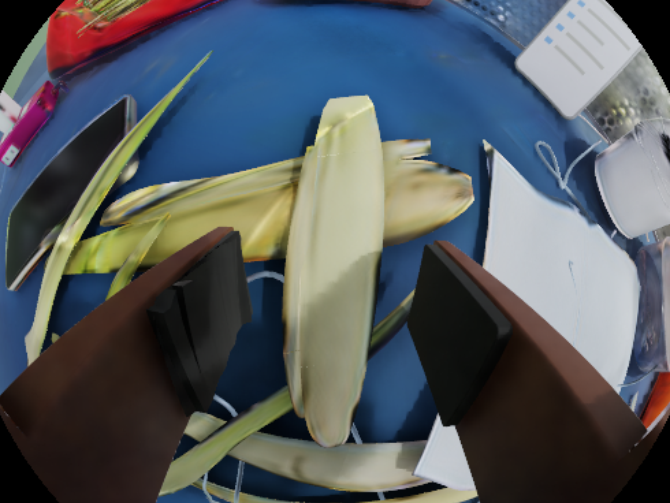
What is the depth value of the white thread spool located at (621, 211)?
A. 5 in B. 4 in
B
What is the depth value of the spot at pixel (591, 276)?
A. 4 in B. 2 in
A
What is the depth value of the palm leaf located at (316, 346)?
A. 6 in B. 1 in C. 3 in D. 11 in
C
What is the depth value of the spot at pixel (123, 354)?
A. 1 in B. 4 in C. 2 in
A
What is the depth value of the spot at pixel (130, 119), in inches? Roughly is fine.
4 in
